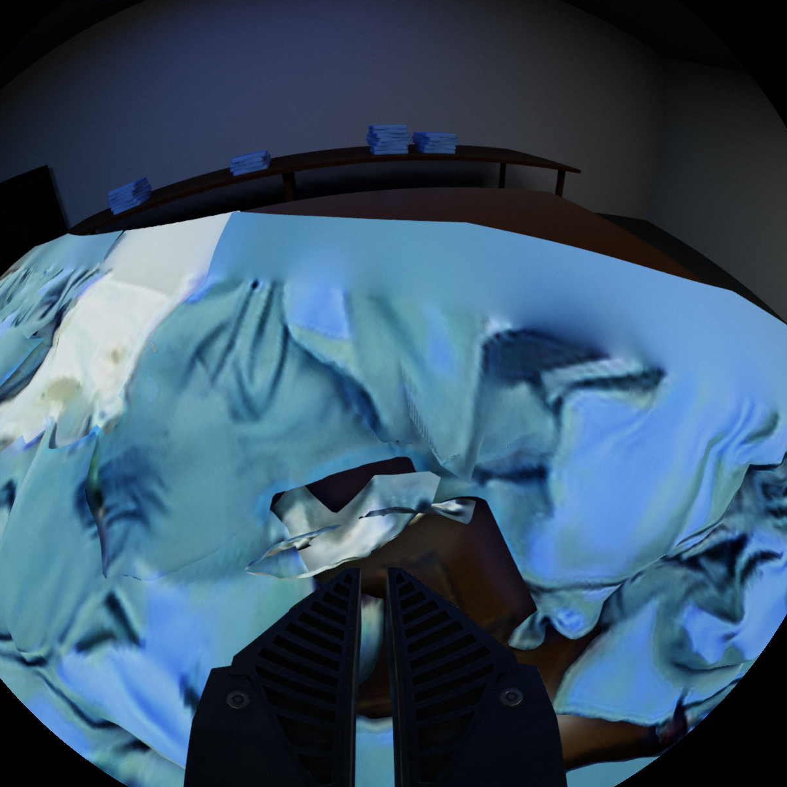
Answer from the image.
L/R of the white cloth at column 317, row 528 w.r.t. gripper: left
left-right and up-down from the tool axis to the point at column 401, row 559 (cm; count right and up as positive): (2, -9)
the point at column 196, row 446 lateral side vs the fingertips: left
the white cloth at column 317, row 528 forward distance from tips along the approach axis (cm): 14
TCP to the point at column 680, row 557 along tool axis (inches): 2
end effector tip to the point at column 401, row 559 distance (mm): 161
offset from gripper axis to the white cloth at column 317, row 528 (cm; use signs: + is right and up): (-4, -6)
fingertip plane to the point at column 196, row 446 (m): 0.13
